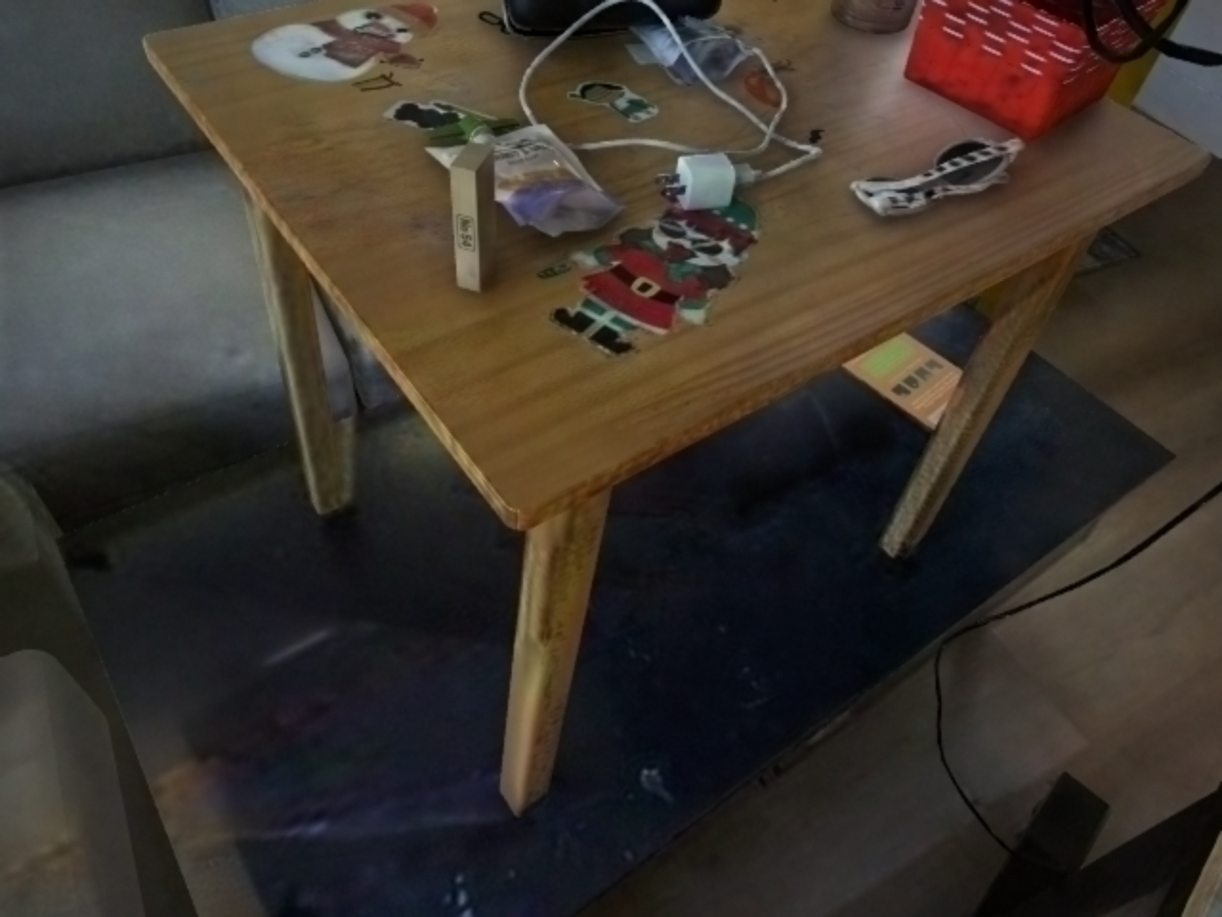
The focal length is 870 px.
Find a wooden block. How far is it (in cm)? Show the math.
Location: (472, 226)
Edges: (471, 141), (475, 292)
Span in the image = sqrt((475 - 471)**2 + (292 - 141)**2) = 151 px
True span ~ 7.9 cm
Depth = focal length * true span / span in the image = 870 * 7.9 / 151 = 45.5 cm
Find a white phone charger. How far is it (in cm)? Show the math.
Location: (703, 176)
Edges: (706, 155), (710, 208)
Span in the image = sqrt((710 - 706)**2 + (208 - 155)**2) = 53 px
True span ~ 3.1 cm
Depth = focal length * true span / span in the image = 870 * 3.1 / 53 = 50.9 cm
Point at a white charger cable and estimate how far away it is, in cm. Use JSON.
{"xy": [816, 151], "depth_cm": 56.3}
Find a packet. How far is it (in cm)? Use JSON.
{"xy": [541, 180], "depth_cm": 50.7}
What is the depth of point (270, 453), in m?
1.069
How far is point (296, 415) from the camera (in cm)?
89.7
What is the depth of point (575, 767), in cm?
85.4
